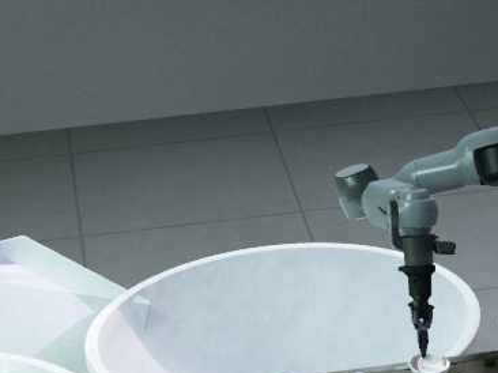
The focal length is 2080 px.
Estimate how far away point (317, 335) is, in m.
5.644
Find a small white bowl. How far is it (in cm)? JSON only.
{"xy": [432, 369], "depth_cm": 442.7}
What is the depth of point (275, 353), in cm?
565.0
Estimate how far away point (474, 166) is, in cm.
456.4
